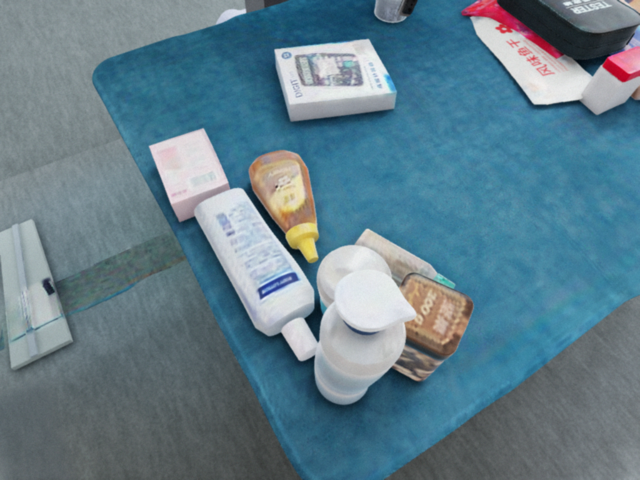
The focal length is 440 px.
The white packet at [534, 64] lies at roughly 69 cm from the camera.
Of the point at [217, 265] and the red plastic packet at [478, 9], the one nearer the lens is the point at [217, 265].
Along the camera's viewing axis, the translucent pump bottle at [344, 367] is 29 cm out.
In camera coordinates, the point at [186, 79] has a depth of 66 cm.
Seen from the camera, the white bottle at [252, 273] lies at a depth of 45 cm.
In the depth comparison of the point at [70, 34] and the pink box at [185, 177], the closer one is the pink box at [185, 177].
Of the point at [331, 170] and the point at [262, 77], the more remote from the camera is the point at [262, 77].
